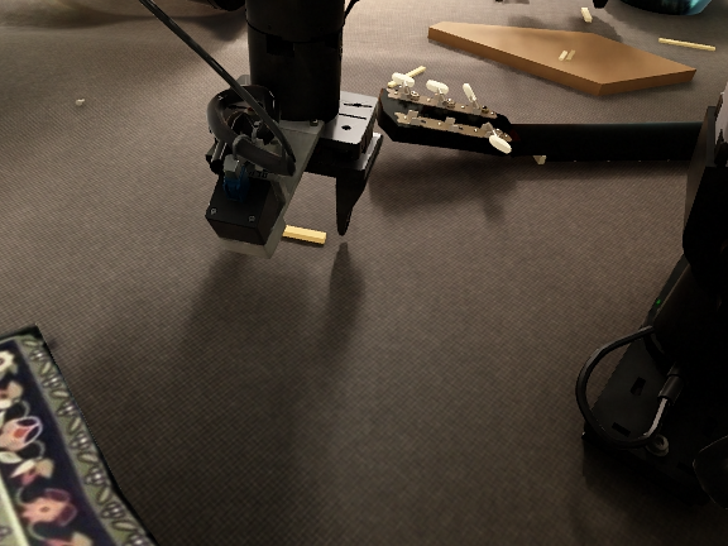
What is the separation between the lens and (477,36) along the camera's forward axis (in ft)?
2.363

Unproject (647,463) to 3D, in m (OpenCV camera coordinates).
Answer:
(0.148, 0.099, 0.294)

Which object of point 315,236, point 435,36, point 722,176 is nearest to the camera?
point 722,176

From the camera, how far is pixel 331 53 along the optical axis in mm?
326

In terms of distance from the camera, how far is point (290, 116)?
0.342 m

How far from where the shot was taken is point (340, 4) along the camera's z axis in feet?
1.026

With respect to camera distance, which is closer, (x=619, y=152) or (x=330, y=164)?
(x=330, y=164)

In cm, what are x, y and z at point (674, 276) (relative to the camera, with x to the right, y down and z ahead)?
(21.9, 0.2, 40.0)

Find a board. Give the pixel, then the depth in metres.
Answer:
[516, 44], 0.707 metres

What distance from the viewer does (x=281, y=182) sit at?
30.6 centimetres

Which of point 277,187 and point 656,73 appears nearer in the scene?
point 277,187

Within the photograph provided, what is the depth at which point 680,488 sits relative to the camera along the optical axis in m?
0.289

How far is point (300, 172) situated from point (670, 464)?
256mm

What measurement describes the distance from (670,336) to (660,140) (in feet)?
0.917

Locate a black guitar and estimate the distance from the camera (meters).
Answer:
[431,125], 0.476 meters

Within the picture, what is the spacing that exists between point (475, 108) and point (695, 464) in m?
0.353

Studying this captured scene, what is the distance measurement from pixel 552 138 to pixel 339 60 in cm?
26.3

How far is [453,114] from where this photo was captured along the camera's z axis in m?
0.507

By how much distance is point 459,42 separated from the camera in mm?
719
